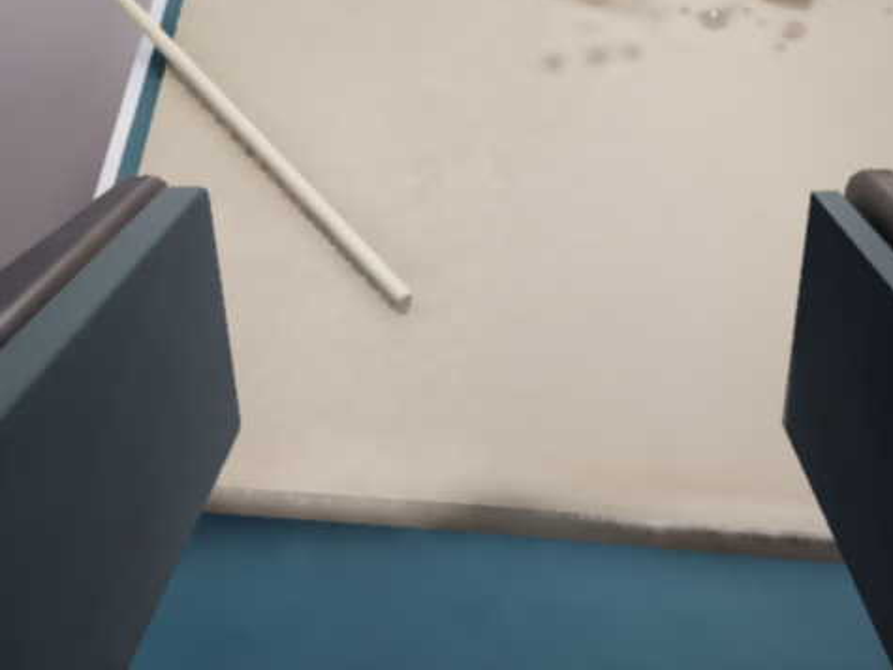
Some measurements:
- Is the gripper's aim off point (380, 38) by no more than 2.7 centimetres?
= No.
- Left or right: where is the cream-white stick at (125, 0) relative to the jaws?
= left
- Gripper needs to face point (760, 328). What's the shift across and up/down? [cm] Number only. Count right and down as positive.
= +5.9, +7.0
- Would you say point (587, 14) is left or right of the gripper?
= right
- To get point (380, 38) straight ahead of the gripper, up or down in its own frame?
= down
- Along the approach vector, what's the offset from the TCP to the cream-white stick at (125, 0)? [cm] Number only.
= 23.7
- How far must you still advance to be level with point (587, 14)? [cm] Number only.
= 22.7
